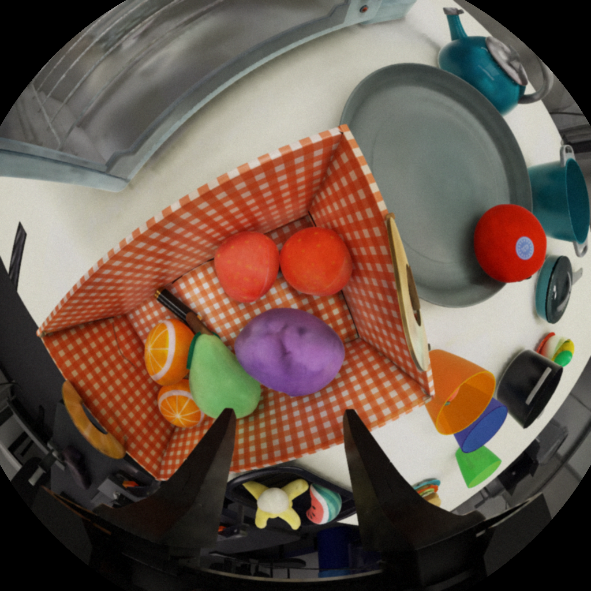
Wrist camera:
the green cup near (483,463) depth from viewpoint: 232 mm
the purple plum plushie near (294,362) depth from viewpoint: 146 mm
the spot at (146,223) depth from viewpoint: 97 mm
